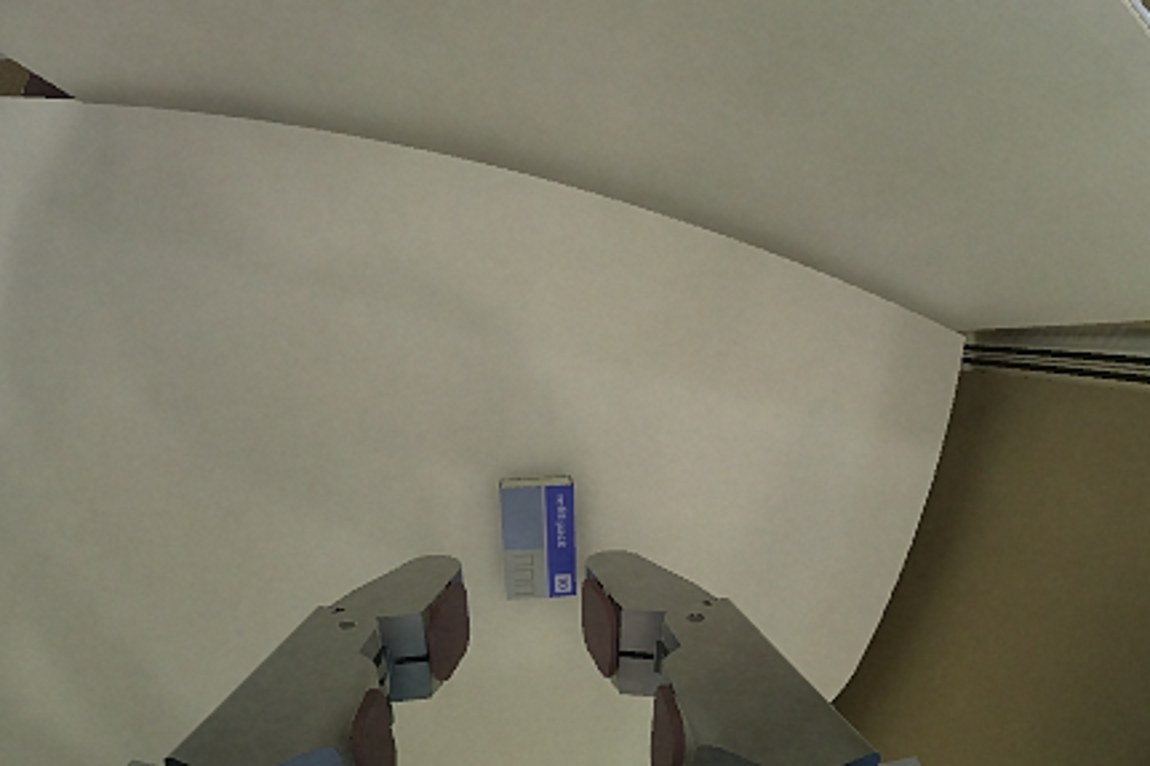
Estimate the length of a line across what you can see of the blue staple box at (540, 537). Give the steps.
Real span ≈ 3.2 cm
Endpoints: (501, 540), (575, 535)
Span in pixels = √((575 − 501)² + (540 − 535)²) = 74 px
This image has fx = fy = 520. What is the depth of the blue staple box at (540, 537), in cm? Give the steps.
Distance = focal length × real span / span in pixels = 520 × 3.2 / 74 = 22.5 cm
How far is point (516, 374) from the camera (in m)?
0.23
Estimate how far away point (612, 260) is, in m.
0.23
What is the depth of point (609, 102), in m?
0.14
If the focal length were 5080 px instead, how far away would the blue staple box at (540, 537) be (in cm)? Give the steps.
Distance = focal length × real span / span in pixels = 5080 × 3.2 / 74 = 219.7 cm
